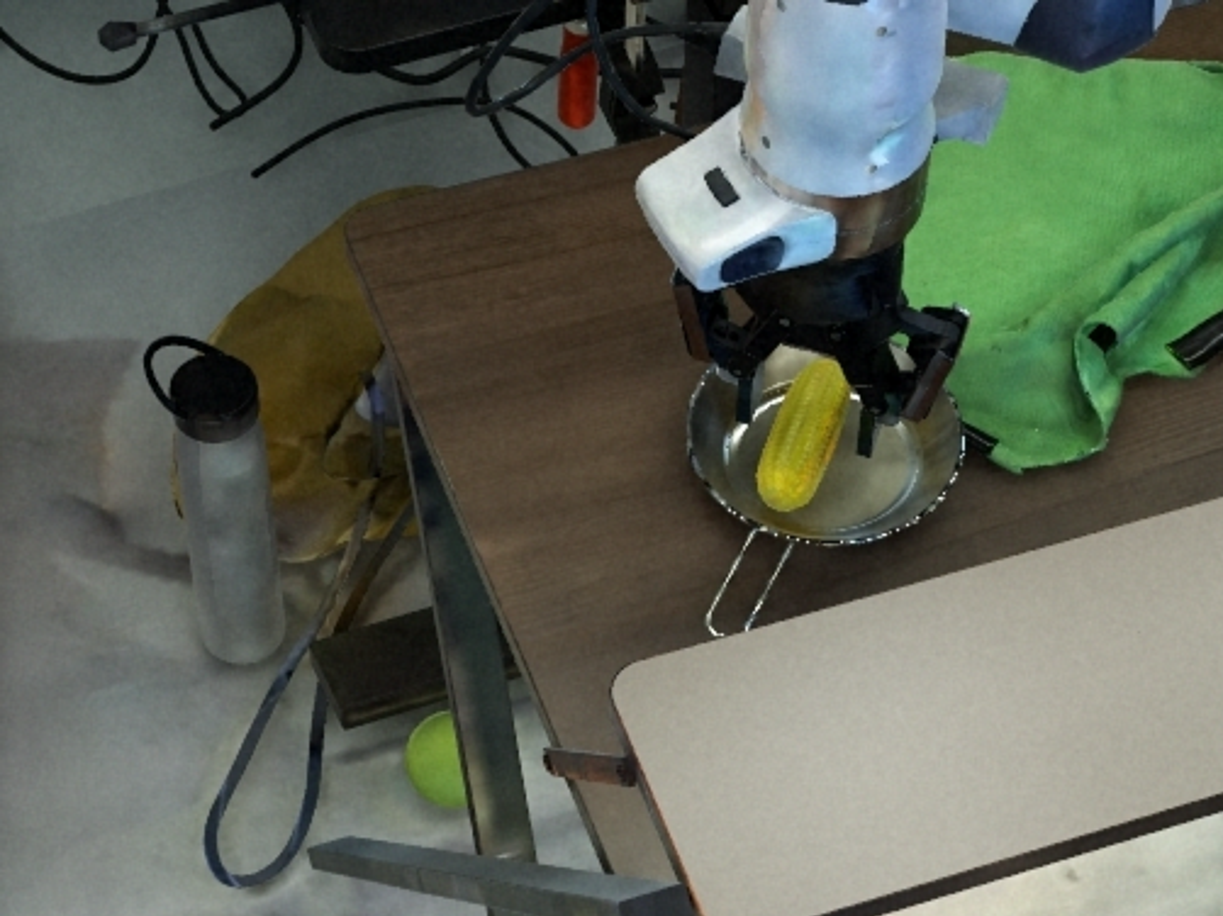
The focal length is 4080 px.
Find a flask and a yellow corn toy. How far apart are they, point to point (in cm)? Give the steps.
Flask: pixel (252, 590), depth: about 270.1 cm
Yellow corn toy: pixel (822, 415), depth: about 199.9 cm
Gap in the image plane: about 40.3 cm
Depth gap = 270.1 - 199.9 = 70.2 cm
Distance = sqrt(gap in the image plane^2 + depth gap^2) = sqrt(40.3^2 + 70.2^2) = 80.9 cm
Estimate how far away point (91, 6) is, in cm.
309.9
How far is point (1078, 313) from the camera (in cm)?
205.4
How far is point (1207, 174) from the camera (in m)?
2.15
